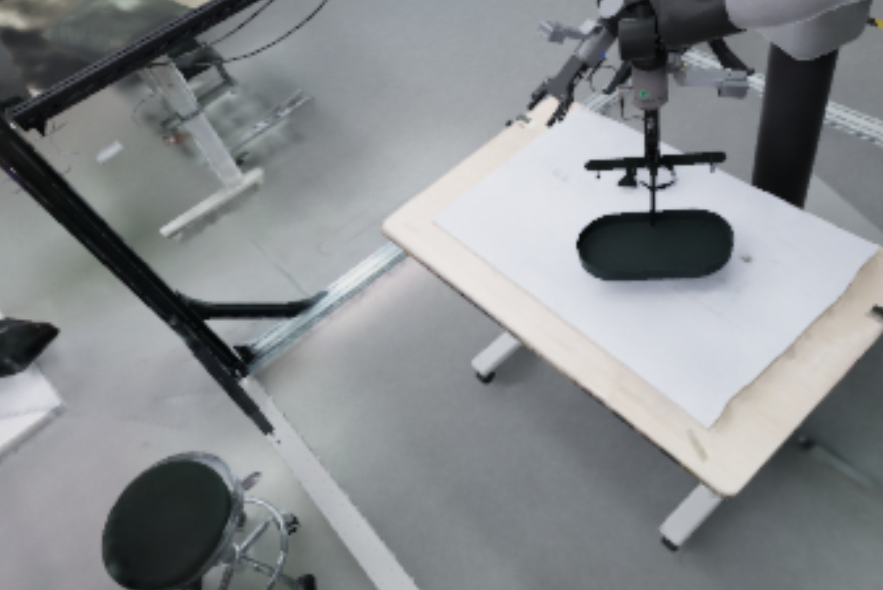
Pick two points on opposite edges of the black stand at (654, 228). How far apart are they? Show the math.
Physical size ≈ 28.5 cm
Edges: (584, 228), (730, 228)
Size in pixels = 730 − 584 = 146 px
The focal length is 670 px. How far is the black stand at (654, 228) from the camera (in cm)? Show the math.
Depth = focal length × physical size ÷ size in pixels = 670 × 28.5 ÷ 146 = 130.8 cm
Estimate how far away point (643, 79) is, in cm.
106.5
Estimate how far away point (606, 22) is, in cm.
140.6
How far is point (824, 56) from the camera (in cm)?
128.0
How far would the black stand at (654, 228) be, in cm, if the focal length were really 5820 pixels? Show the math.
Depth = focal length × physical size ÷ size in pixels = 5820 × 28.5 ÷ 146 = 1136.1 cm
